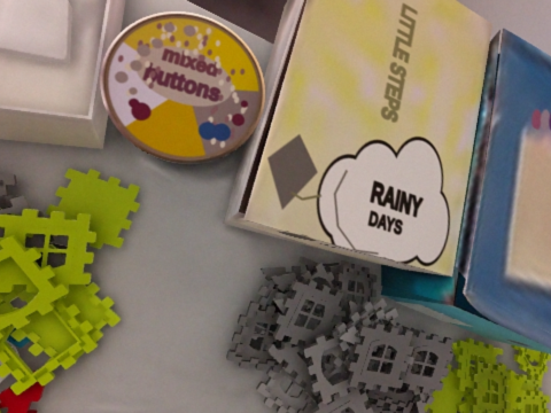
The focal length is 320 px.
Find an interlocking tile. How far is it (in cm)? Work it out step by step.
Position in the image: (437, 384)
Edge pixels: (419, 386), (436, 334)
Span in the image = √((436 − 419)² + (386 − 334)²) = 55 px
True span ≈ 4.9 cm
Depth = focal length × true span ÷ span in the image = 320 × 4.9 ÷ 55 = 28.5 cm
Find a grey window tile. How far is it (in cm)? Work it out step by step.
Position in the image: (390, 380)
Edge pixels: (369, 389), (389, 326)
Span in the image = √((389 − 369)² + (389 − 326)²) = 66 px
True span ≈ 5.3 cm
Depth = focal length × true span ÷ span in the image = 320 × 5.3 ÷ 66 = 25.7 cm
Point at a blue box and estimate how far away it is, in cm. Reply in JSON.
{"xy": [518, 267], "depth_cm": 26.1}
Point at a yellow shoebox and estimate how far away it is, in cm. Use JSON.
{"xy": [392, 171], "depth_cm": 23.0}
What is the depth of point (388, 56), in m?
0.240
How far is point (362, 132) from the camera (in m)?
0.224
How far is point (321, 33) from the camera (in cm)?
22.1
